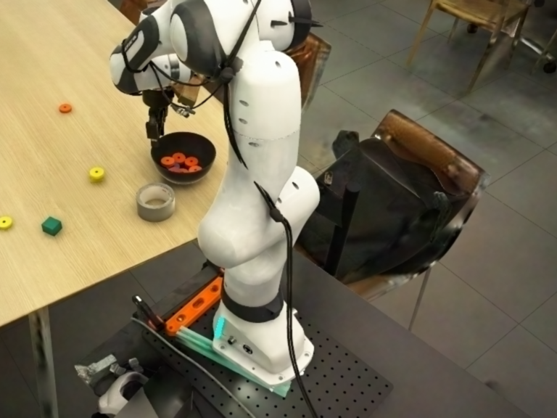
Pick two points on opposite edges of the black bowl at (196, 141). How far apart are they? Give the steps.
Actual size ≈ 16.9 cm
Opposite edges: (151, 157), (215, 157)
Size in the image = 215 - 151 = 64 px
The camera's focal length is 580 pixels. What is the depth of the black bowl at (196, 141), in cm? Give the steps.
Depth = focal length · actual size / size in the image = 580 · 16.9 / 64 = 153.2 cm
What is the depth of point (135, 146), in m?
1.65
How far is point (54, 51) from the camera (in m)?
2.00
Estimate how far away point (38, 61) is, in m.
1.95
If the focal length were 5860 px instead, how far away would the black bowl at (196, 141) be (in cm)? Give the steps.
Depth = focal length · actual size / size in the image = 5860 · 16.9 / 64 = 1547.4 cm
